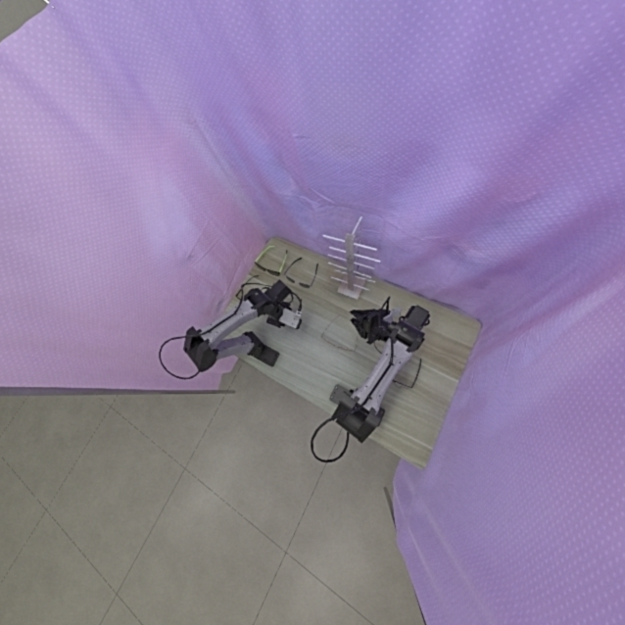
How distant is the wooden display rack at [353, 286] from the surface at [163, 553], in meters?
2.04 m
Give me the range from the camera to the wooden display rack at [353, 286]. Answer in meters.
1.13 m
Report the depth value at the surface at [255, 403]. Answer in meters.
1.84 m
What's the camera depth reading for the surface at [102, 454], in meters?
1.89 m
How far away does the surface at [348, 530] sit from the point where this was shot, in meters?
1.59 m
